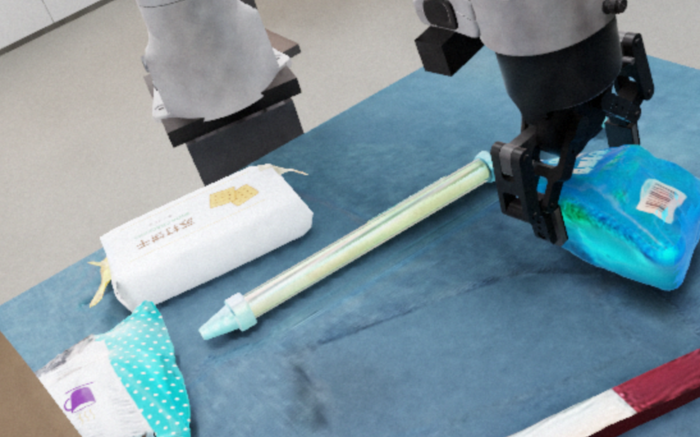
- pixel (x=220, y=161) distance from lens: 1005 mm
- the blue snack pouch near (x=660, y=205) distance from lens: 558 mm
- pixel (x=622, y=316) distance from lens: 580 mm
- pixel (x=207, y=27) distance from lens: 937 mm
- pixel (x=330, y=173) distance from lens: 839 mm
